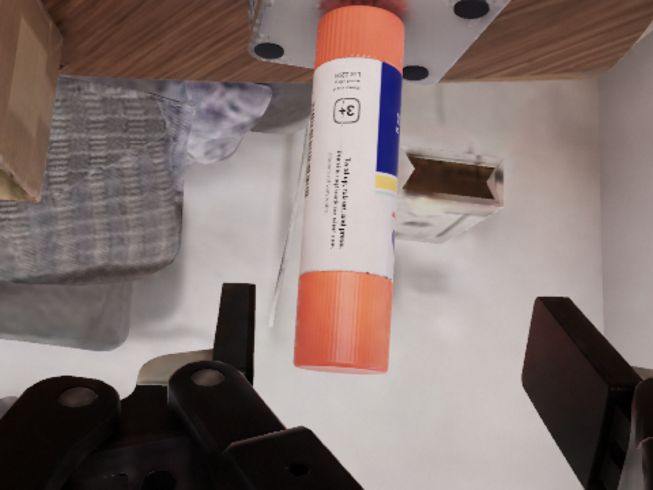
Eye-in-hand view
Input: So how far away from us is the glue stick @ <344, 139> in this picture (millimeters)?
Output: 221 mm.
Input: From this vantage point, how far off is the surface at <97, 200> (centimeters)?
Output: 149.7 cm.
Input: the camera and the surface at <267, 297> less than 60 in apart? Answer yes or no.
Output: No.
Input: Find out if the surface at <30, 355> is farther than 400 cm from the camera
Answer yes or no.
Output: No.
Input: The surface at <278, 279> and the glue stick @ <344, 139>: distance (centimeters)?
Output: 193.0 cm.
